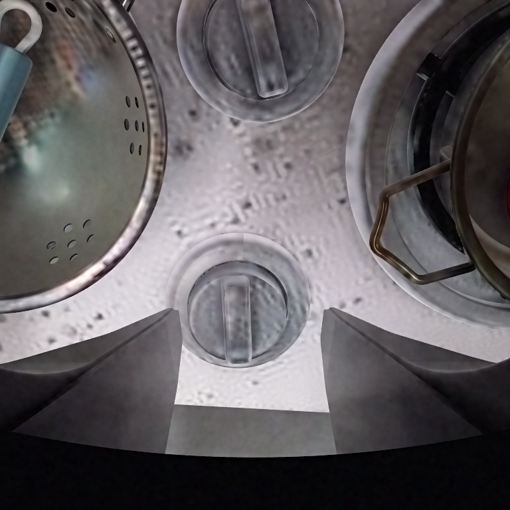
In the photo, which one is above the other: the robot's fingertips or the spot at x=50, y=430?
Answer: The robot's fingertips
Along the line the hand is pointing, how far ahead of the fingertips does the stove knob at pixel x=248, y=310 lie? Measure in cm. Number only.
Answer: 4.2
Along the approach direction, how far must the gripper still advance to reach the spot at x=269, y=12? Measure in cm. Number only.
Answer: 8.3
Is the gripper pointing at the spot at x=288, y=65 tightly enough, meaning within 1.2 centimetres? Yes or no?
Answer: No
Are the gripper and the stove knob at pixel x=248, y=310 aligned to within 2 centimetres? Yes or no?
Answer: No
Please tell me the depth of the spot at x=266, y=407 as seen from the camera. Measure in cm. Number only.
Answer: 23.5
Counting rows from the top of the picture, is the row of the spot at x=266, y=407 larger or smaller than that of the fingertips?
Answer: Larger
